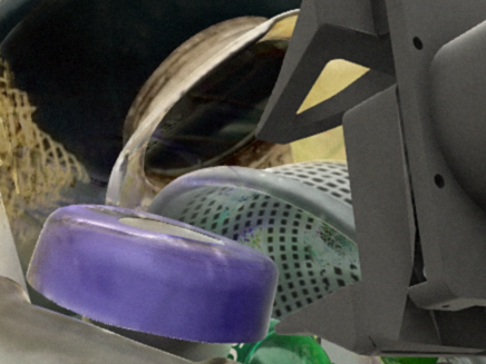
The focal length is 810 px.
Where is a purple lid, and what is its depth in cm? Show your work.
Position in the image: (184, 267)
Edge pixels: (35, 245), (273, 304)
Size in pixels = sqrt((273 - 35)^2 + (304 - 245)^2) = 245 px
Real size: about 9.9 cm
Depth = focal length * real size / size in pixels = 810 * 9.9 / 245 = 32.7 cm
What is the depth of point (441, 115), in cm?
21.2
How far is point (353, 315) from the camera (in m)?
0.22
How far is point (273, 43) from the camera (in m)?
0.58
